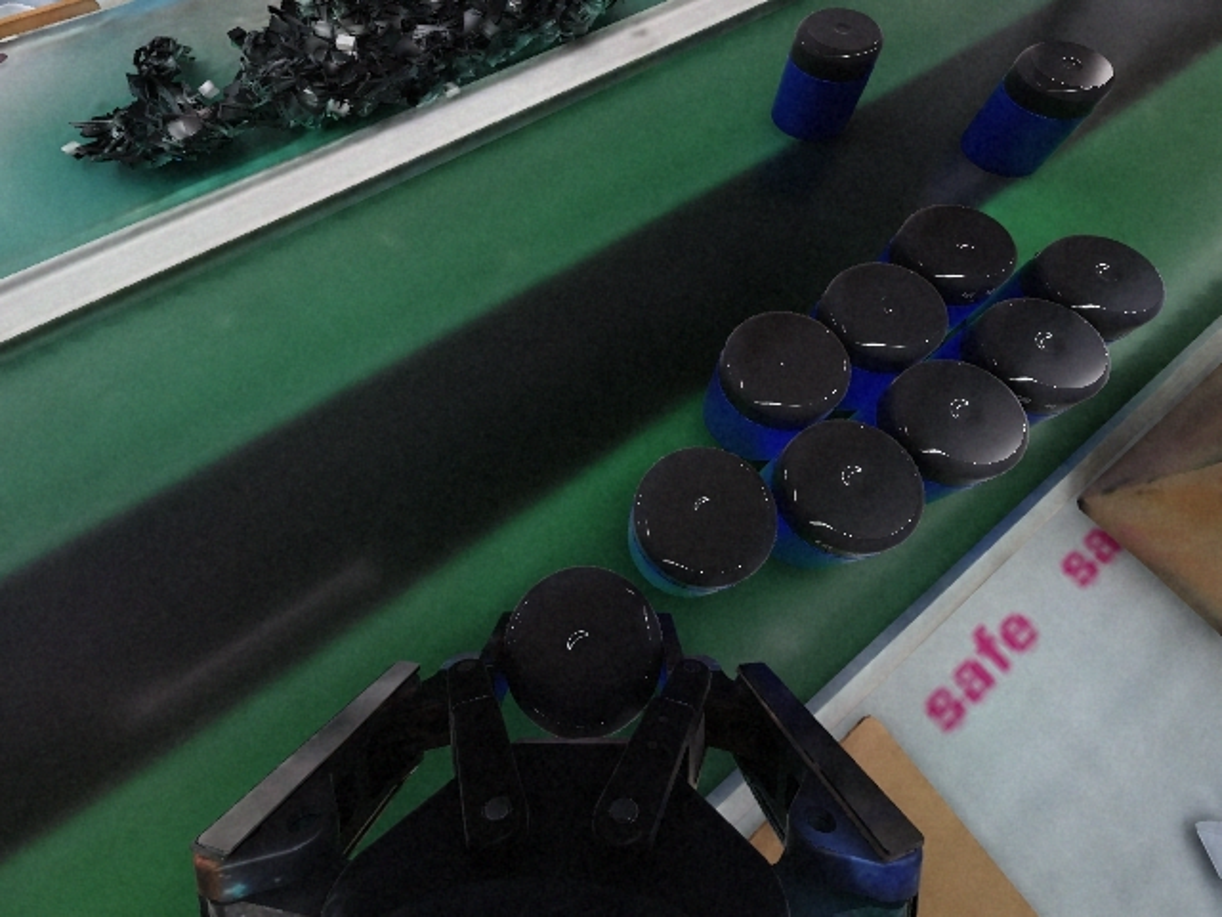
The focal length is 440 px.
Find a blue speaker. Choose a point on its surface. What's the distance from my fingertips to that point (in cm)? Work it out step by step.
Where the fingertips would meet: at (587, 629), depth: about 18.8 cm
Blue speaker: at (573, 652), depth: about 15.4 cm
Forward = object depth - fingertip depth = 15.4 - 18.8 = -3.4 cm
Right of the fingertips: about -0.3 cm
Down from the fingertips: about -0.5 cm
Straight-line distance = sqrt(forward^2 + right^2 + down^2) = sqrt((-3.4)^2 + (-0.3)^2 + (-0.5)^2) = 3.4 cm
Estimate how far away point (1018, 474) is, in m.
0.235
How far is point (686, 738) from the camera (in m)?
0.107
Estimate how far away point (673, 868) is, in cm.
8.1
